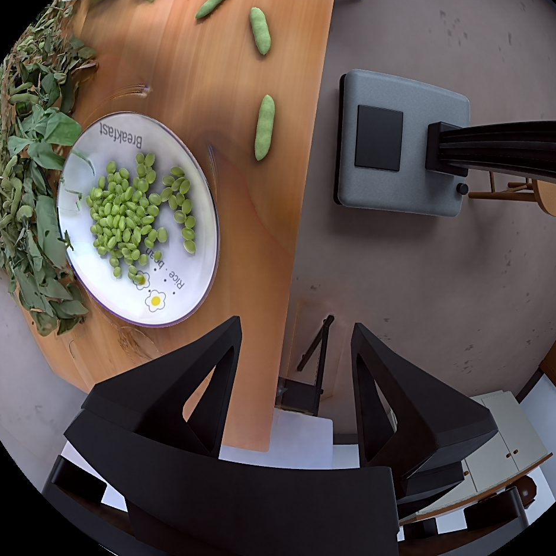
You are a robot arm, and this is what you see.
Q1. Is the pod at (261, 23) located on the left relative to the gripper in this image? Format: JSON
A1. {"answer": true}

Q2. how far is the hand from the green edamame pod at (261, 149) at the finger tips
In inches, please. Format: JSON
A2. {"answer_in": 5.4}

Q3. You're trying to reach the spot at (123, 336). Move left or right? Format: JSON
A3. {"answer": "left"}

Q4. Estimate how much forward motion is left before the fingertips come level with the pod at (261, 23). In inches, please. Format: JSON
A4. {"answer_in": 4.6}

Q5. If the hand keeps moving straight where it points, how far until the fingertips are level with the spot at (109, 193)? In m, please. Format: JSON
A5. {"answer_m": 0.099}

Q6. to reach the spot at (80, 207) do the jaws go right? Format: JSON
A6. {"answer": false}

